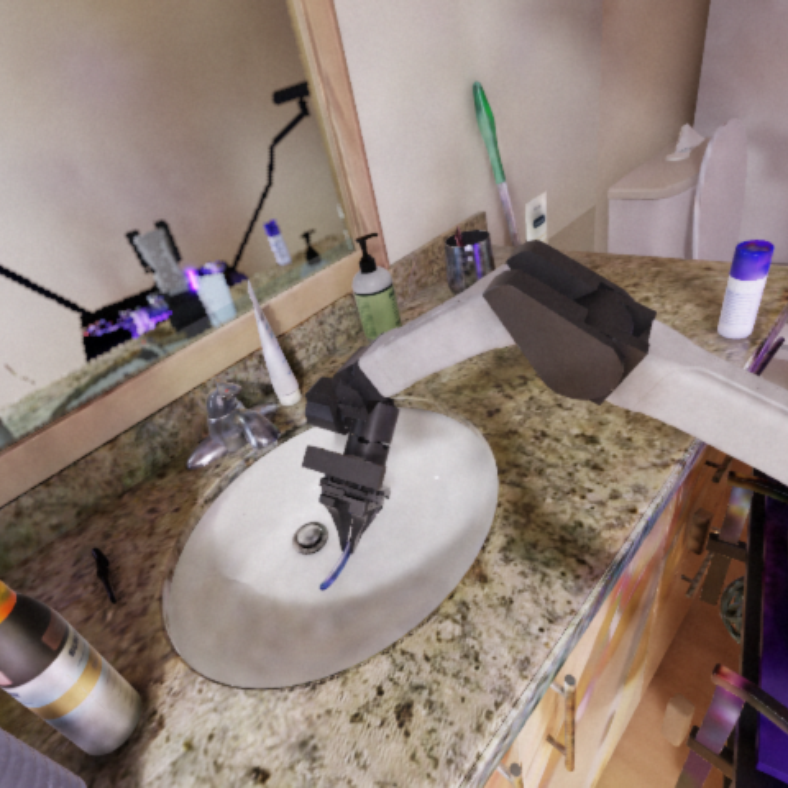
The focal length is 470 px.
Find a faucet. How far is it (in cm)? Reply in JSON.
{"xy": [245, 429], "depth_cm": 59.4}
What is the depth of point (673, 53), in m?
1.45
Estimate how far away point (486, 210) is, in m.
1.07
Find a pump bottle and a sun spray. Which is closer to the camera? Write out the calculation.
Pump bottle: pixel (376, 309), depth ≈ 78.3 cm
Sun spray: pixel (79, 688), depth ≈ 35.6 cm
Comparison: 35.6 < 78.3
Closer to the camera: sun spray
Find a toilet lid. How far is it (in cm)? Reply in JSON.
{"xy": [718, 204], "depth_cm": 138.2}
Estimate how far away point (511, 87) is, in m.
1.00
